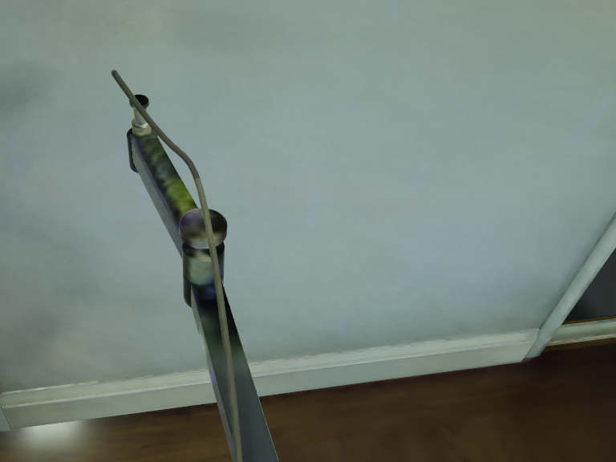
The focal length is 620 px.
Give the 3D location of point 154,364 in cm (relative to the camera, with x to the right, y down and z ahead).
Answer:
(-33.5, 29.1, 134.6)

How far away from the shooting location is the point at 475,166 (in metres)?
1.121

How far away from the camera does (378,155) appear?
1.049m

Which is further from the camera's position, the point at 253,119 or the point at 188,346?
the point at 188,346

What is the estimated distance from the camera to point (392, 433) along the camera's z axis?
4.916ft

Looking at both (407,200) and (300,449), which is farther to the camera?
(300,449)

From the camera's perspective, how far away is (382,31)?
0.879 meters

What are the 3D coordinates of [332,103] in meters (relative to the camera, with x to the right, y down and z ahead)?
(0.038, -0.196, 0.950)

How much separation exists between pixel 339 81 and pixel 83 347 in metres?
0.754

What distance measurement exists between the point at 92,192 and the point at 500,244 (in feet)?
2.714

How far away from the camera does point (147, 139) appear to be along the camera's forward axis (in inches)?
18.36

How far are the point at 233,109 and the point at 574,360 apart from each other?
50.94 inches

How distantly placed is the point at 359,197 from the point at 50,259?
548mm

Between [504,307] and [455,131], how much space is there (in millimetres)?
617

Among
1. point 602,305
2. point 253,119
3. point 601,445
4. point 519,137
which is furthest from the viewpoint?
point 602,305

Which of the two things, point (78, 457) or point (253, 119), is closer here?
point (253, 119)

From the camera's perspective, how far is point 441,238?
4.107 ft

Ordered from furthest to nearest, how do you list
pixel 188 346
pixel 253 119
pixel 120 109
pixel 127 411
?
pixel 127 411 → pixel 188 346 → pixel 253 119 → pixel 120 109

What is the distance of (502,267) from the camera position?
1375 mm

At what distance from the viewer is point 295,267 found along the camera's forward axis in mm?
1215

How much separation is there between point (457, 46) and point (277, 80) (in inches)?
10.86

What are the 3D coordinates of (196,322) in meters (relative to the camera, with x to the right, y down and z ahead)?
(-0.071, 0.058, 0.392)

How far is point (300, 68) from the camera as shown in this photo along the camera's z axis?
2.929 feet
